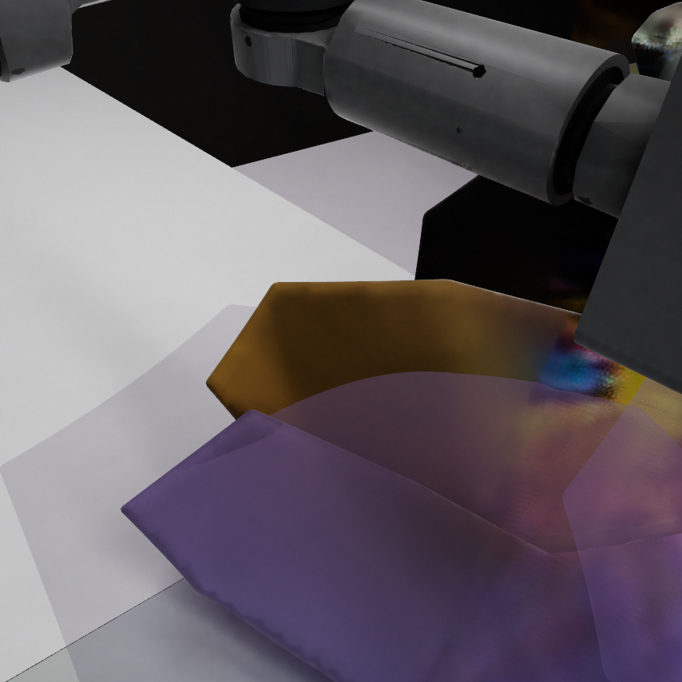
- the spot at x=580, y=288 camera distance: 36.8 centimetres
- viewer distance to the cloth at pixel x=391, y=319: 31.6 centimetres
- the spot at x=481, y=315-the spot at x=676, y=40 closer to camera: the spot at x=481, y=315
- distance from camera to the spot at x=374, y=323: 31.7 centimetres
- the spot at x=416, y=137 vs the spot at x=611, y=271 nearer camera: the spot at x=611, y=271
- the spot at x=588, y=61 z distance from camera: 16.5 centimetres
